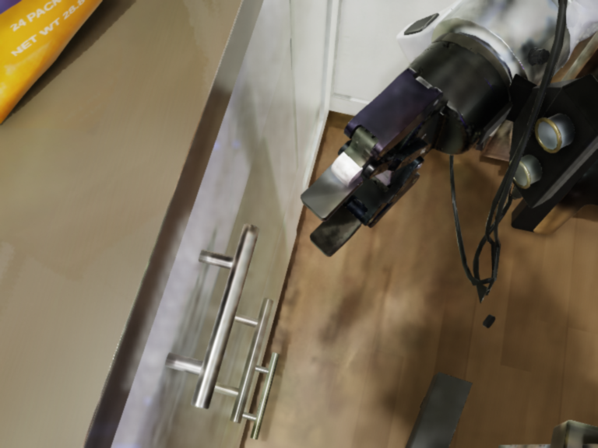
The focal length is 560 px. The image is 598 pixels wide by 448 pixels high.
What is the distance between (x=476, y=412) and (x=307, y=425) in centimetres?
33.5

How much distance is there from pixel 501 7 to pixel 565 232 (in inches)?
38.94

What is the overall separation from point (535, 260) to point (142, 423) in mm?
1061

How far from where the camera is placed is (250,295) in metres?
0.678

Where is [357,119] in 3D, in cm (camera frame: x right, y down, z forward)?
(3.4, -6.1, 33.0)

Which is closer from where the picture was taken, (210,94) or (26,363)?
(26,363)

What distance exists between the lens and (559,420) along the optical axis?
1.105 m

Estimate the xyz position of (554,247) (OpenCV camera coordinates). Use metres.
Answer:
(0.558, 0.052, 1.229)

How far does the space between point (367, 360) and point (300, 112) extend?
23.37 inches

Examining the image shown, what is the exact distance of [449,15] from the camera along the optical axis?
401 mm

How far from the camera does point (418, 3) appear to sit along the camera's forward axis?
87.3cm

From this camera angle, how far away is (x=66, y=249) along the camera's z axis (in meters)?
0.274

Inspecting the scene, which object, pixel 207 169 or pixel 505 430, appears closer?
pixel 207 169

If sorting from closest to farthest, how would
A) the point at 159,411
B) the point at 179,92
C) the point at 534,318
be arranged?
the point at 179,92
the point at 159,411
the point at 534,318

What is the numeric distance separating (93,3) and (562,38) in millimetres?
278

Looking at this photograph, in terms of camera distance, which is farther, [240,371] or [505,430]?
[505,430]

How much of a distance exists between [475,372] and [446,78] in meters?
0.901

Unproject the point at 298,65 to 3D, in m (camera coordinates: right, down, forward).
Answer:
(0.000, -0.183, 0.648)

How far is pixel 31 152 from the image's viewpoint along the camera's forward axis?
292 mm

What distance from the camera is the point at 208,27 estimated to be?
31.9 centimetres

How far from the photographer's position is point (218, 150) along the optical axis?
38.7 cm

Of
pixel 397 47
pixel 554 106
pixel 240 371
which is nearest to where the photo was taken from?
pixel 554 106

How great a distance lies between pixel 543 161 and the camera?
1.315ft
